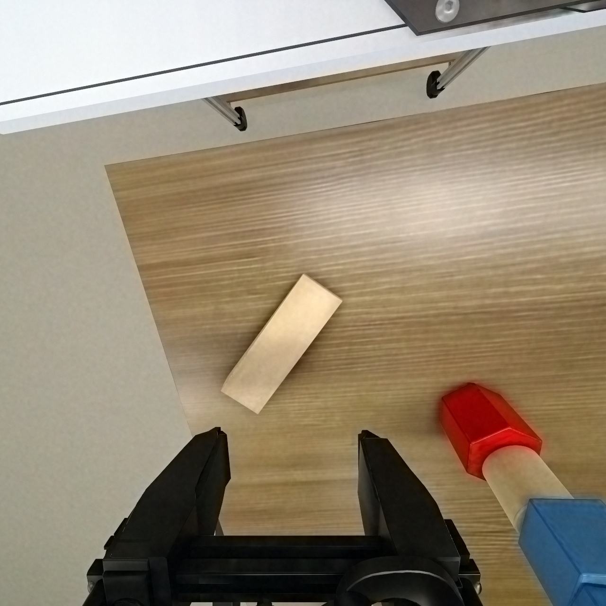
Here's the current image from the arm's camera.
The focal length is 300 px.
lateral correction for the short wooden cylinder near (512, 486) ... right
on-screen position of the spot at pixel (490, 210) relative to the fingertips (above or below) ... above
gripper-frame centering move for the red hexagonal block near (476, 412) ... 11 cm to the right / 1 cm down
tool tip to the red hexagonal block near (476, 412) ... 12 cm
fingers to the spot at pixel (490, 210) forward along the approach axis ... 6 cm
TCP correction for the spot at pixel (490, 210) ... 10 cm to the right / 10 cm up
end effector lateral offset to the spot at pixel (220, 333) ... 5 cm to the left
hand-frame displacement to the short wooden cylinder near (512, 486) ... 11 cm to the right / 3 cm down / 1 cm forward
